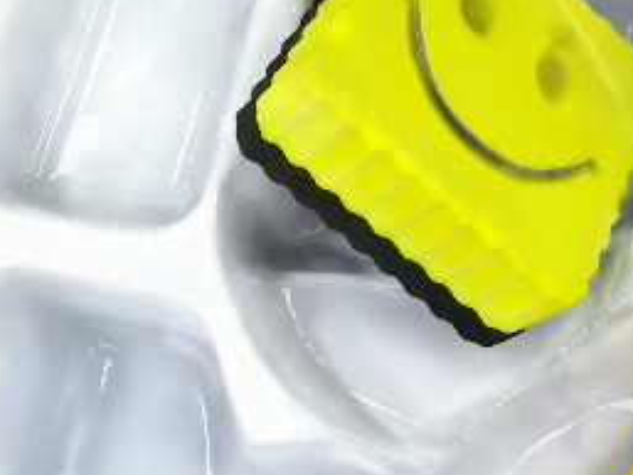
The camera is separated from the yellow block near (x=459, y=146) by 7 inches.
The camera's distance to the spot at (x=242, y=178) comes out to 8 inches.
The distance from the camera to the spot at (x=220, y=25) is 9 inches.
